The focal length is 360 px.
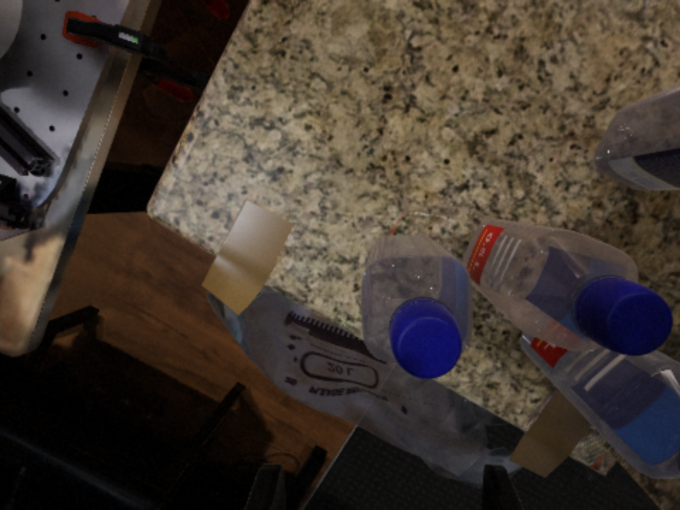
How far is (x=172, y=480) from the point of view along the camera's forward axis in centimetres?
89.8

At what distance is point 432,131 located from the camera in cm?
30.3

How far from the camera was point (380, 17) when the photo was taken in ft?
0.969

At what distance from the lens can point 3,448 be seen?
2.764ft

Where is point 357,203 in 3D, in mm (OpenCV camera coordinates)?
(18, -45, 319)

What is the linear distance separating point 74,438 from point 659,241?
3.777ft

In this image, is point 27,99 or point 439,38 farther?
point 27,99

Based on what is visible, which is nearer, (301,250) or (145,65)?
(301,250)

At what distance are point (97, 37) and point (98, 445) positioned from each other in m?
0.900

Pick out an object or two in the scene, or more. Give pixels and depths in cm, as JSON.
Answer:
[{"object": "blue capped water bottle", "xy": [393, 276], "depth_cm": 18.4}]

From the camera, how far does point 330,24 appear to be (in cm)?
30.1

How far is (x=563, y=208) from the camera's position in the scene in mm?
297

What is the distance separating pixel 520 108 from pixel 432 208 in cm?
11.0

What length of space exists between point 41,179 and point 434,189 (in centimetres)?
41.7

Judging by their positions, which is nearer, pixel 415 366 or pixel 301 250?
pixel 415 366

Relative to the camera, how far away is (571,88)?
11.15 inches

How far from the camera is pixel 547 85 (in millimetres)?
285

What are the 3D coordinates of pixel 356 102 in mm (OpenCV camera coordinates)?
(16, -129, 307)
